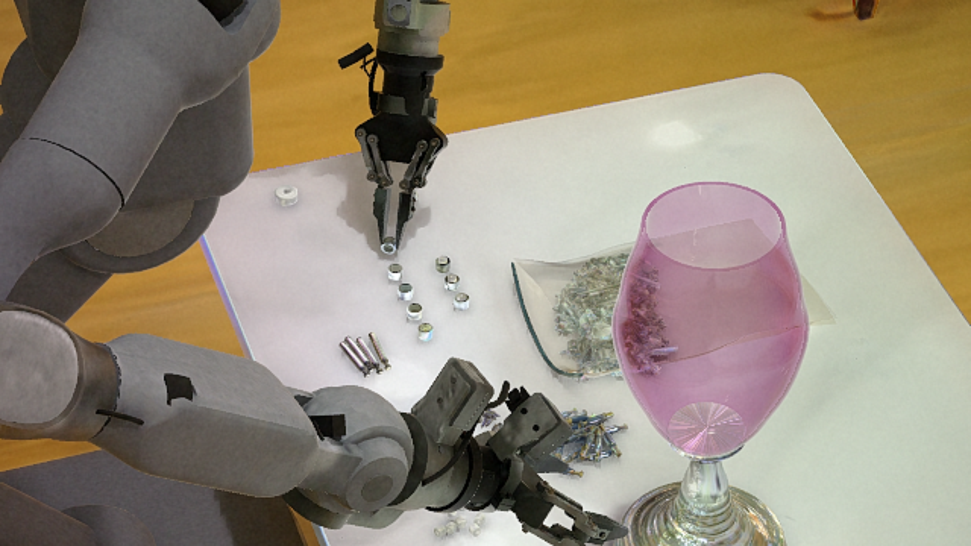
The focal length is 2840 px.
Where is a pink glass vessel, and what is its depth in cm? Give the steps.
Location: (698, 261)
Endpoints: (619, 364), (800, 364)
Size in the image = 800 - 619 = 181 px
Physical size ≈ 15.2 cm
Depth = focal length · physical size / size in the image = 2840 · 15.2 / 181 = 238.5 cm
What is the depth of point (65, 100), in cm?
199.1
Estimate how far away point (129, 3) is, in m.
2.019
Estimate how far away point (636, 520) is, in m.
2.580
